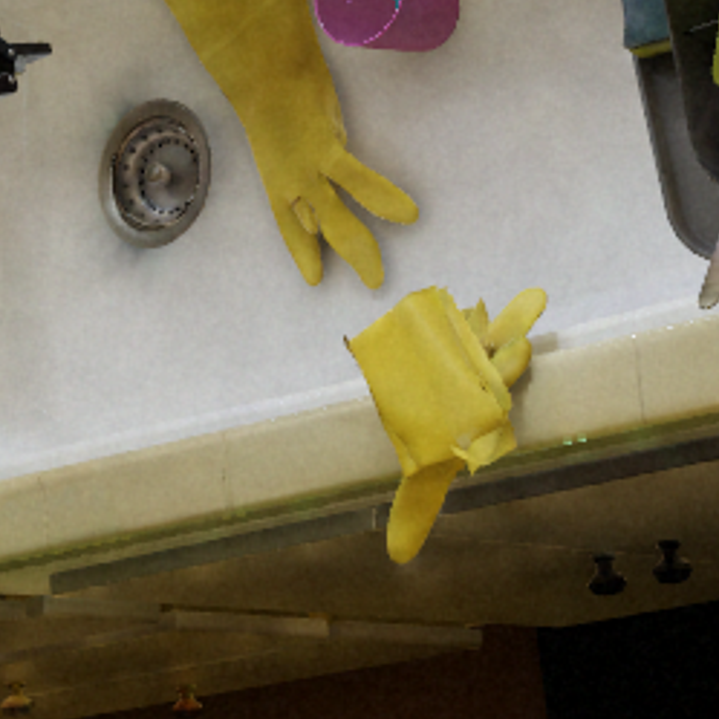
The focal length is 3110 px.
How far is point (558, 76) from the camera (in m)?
2.108
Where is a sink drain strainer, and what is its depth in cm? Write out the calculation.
Location: (157, 160)
Edges: (158, 121), (158, 227)
Size in the image = 227 - 121 = 106 px
True size ≈ 7.9 cm
Distance from the camera = focal length × true size / size in the image = 3110 × 7.9 / 106 = 231.8 cm
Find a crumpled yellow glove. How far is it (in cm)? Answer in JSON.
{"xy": [443, 368], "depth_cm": 185.1}
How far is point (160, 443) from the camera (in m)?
2.066
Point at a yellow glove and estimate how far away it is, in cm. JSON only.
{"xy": [243, 27], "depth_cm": 229.1}
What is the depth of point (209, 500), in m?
1.989
